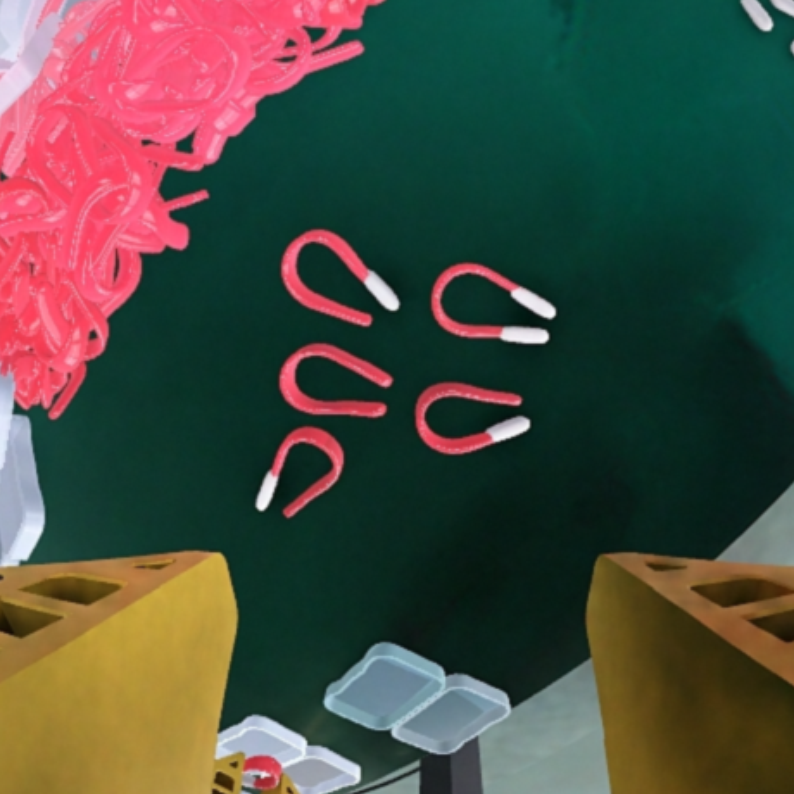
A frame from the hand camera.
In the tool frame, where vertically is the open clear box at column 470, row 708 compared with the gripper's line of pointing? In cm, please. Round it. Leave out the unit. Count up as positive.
-17
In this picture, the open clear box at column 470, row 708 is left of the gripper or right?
right
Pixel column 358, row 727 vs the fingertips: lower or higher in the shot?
lower
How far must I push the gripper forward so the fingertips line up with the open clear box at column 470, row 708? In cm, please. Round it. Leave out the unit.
10
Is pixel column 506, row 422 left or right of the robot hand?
right
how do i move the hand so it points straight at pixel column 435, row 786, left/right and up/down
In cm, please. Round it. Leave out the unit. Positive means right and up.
[1, -41]
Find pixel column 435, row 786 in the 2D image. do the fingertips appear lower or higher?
higher
